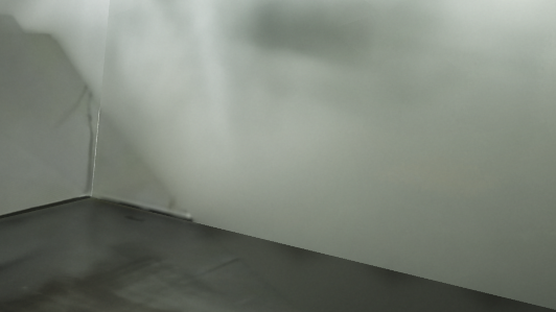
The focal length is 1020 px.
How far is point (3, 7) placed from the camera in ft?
4.885

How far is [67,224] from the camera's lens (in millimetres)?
1581

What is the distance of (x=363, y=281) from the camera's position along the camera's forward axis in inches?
58.75

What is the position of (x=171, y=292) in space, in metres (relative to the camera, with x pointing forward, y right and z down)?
(1.318, -0.136, 0.176)

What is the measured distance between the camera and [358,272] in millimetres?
1535

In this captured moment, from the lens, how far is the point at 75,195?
68.44 inches

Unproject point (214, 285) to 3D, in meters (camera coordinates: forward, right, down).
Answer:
(1.374, -0.085, 0.174)

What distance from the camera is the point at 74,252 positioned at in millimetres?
1441

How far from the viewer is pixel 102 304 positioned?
1238 mm

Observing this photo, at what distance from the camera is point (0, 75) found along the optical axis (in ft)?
4.947

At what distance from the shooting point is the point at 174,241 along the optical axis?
156.9 centimetres

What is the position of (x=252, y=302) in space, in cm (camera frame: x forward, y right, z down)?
(132.4, -3.3, 18.9)
